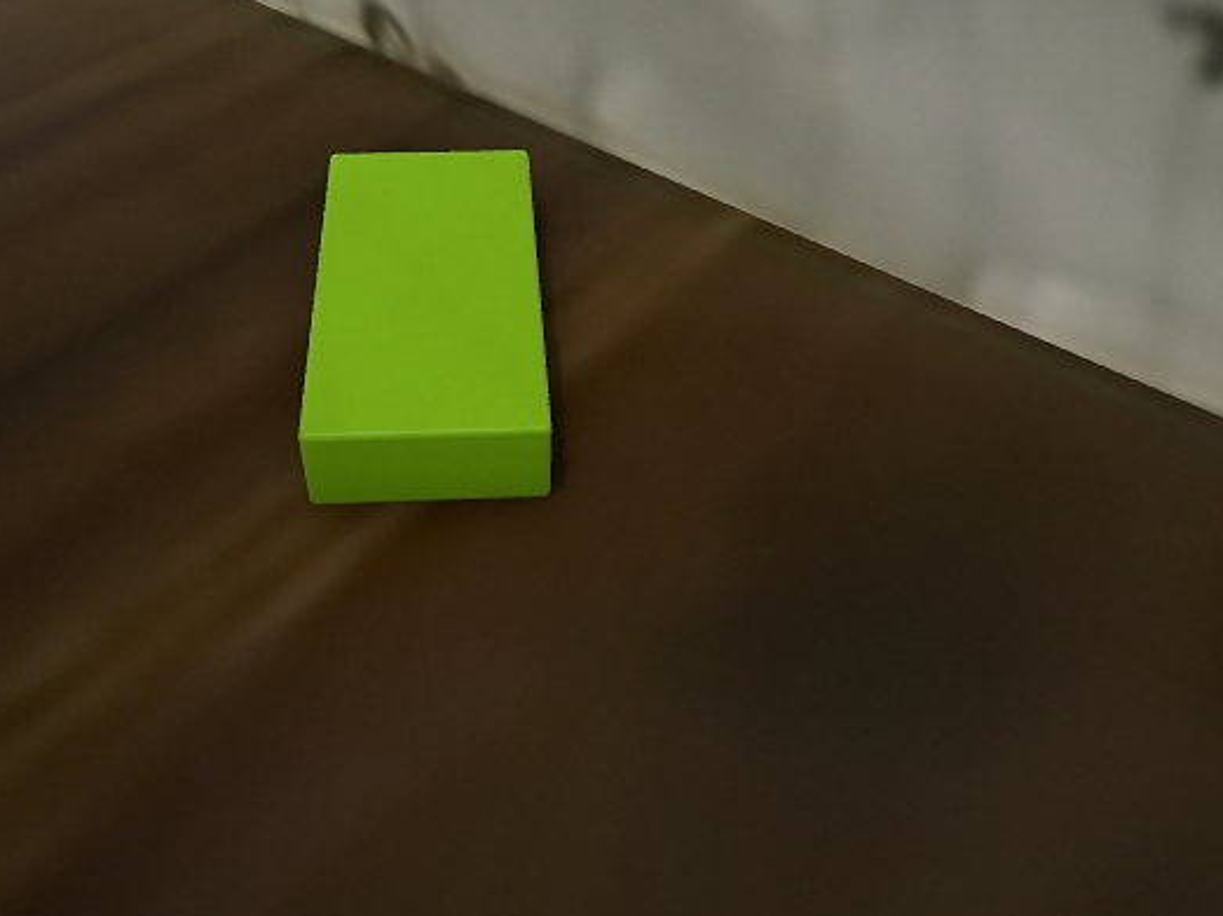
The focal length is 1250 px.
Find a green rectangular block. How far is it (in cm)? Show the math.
Pixel: (432, 310)
Edge pixels: (311, 329), (543, 324)
Apparent span = √((543 - 311)² + (329 - 324)²) = 232 px
Physical span ≈ 2.7 cm
Depth = focal length · physical span / apparent span = 1250 · 2.7 / 232 = 14.5 cm
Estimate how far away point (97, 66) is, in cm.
20.9
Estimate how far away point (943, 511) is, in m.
0.142
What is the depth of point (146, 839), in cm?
11.3
